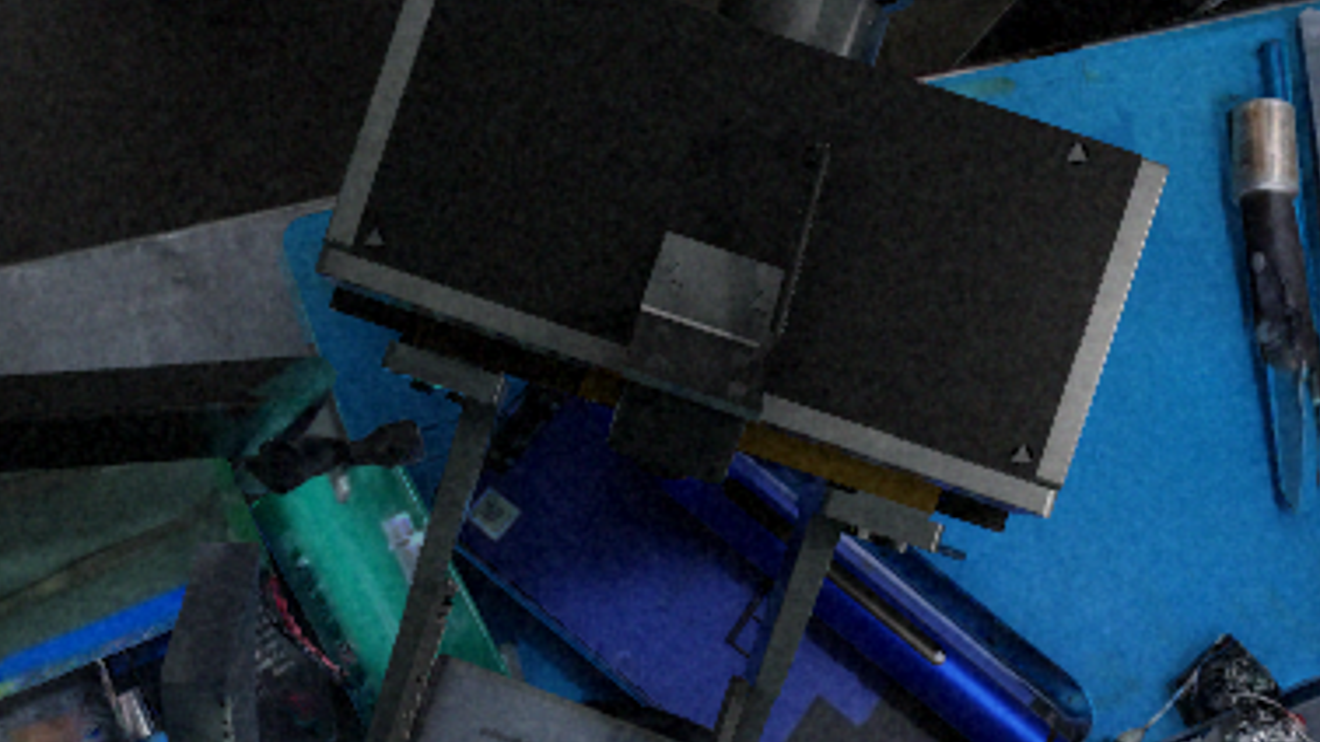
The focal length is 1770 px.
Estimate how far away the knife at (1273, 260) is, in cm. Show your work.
True size ~ 12.6 cm
Opposite edges: (1257, 98), (1298, 513)
Size in pixels = sqrt((1298 - 1257)**2 + (513 - 98)**2) = 417 px
Depth = focal length * true size / size in pixels = 1770 * 12.6 / 417 = 53.5 cm
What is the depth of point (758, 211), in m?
0.364
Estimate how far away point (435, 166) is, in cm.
36.5
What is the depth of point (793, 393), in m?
0.363
